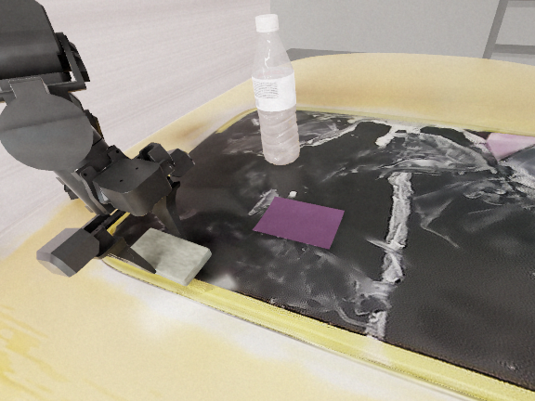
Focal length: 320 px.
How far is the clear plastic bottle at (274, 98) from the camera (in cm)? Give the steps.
Real size: about 20.2 cm
Endpoints: (269, 31), (279, 165)
Size in the image = sqrt((279 - 269)^2 + (165 - 31)^2) = 134 px
Distance = focal length * real size / size in the image = 320 * 20.2 / 134 = 48.2 cm
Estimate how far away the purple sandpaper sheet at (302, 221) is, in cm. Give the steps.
Real size: about 10.6 cm
Endpoints: (265, 212), (337, 230)
Size in the image = sqrt((337 - 265)^2 + (230 - 212)^2) = 74 px
Distance = focal length * real size / size in the image = 320 * 10.6 / 74 = 45.8 cm
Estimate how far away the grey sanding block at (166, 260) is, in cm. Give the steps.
Real size: about 5.5 cm
Endpoints: (160, 275), (177, 236)
Size in the image = sqrt((177 - 160)^2 + (275 - 236)^2) = 43 px
Distance = focal length * real size / size in the image = 320 * 5.5 / 43 = 40.9 cm
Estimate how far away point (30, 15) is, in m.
0.287
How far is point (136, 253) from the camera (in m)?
0.367
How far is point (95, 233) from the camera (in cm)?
32.6
